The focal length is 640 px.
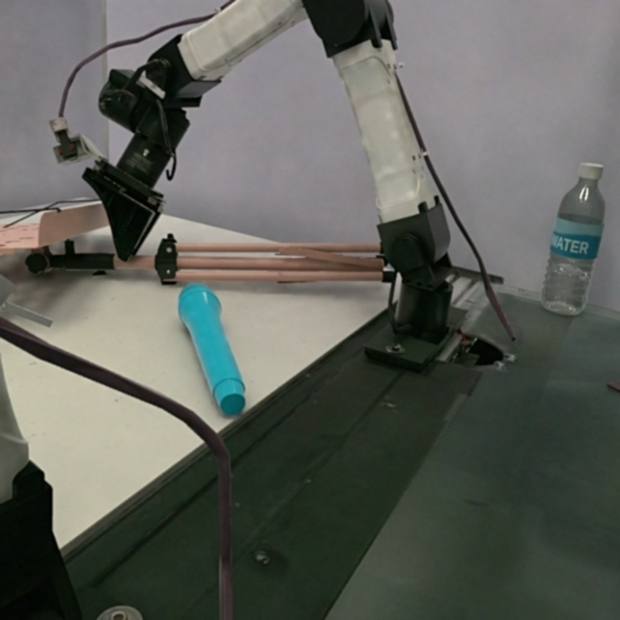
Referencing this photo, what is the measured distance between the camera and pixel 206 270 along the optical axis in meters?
0.959

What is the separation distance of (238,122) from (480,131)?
0.447 meters

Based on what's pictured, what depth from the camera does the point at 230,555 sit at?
12.40 inches

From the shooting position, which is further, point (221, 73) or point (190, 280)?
point (190, 280)

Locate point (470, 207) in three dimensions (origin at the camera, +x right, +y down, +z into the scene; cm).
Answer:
(26.2, -16.7, 103.9)

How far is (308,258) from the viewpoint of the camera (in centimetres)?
90.2

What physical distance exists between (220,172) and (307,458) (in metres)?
0.816

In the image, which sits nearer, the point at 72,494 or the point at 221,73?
the point at 72,494

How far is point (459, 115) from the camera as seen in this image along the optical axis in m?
1.005

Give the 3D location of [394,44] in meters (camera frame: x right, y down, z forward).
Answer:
(0.096, -0.301, 0.722)

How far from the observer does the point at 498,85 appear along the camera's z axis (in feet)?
3.176

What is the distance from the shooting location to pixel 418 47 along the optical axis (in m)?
1.004

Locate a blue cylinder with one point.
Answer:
(222,382)

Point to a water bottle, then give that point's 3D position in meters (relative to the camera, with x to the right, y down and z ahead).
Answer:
(559, 295), at (0.355, -0.021, 0.908)

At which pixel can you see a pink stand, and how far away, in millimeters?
(64,226), 753 millimeters

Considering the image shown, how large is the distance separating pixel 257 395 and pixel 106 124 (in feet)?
3.157

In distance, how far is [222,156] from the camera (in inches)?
48.02

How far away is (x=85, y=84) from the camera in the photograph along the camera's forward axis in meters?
1.268

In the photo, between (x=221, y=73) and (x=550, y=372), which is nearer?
(x=550, y=372)

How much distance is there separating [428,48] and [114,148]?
686 mm
